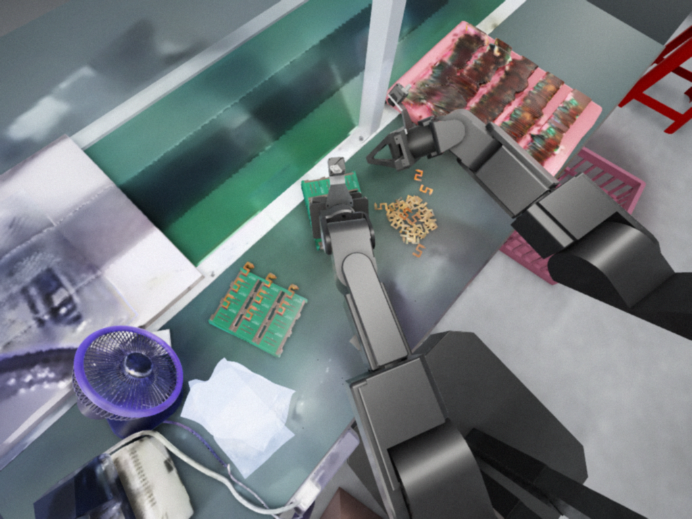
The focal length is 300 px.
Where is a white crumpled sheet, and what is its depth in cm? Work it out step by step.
Pixel: (249, 432)
Edge pixels: (210, 377), (281, 445)
Size in pixels = √((281 − 210)² + (445 − 377)²) = 98 px
Physical size ≈ 17.0 cm
Depth = focal length × physical size ÷ size in pixels = 300 × 17.0 ÷ 98 = 52.0 cm
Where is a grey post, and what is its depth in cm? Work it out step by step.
Pixel: (372, 102)
Edge pixels: (364, 65), (391, 68)
Size in pixels = √((391 − 364)² + (68 − 65)²) = 27 px
Physical size ≈ 5.1 cm
Depth = focal length × physical size ÷ size in pixels = 300 × 5.1 ÷ 27 = 56.7 cm
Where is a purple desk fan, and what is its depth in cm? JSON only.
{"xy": [107, 383], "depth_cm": 38.1}
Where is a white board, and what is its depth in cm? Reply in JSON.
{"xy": [87, 209], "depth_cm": 60.1}
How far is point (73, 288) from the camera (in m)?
0.544
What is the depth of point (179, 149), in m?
0.681
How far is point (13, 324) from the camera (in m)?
0.519
